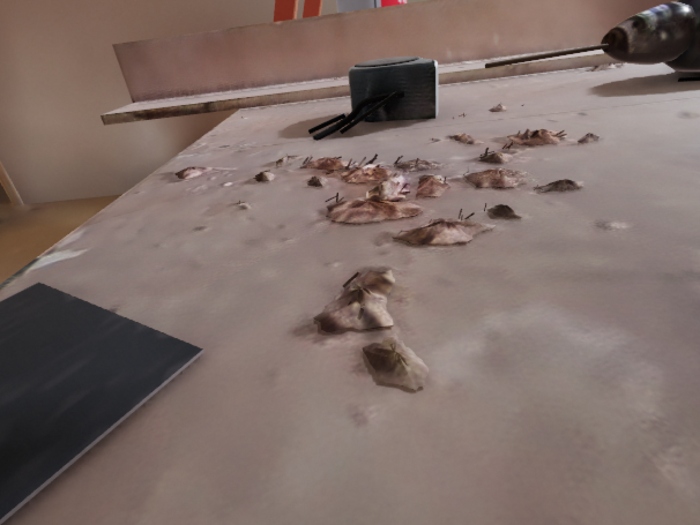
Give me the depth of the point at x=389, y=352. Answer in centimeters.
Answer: 10.0
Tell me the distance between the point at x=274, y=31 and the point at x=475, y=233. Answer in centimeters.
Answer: 48.0
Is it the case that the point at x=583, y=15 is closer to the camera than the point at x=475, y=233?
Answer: no
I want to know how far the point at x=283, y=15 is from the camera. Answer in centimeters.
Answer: 118.7
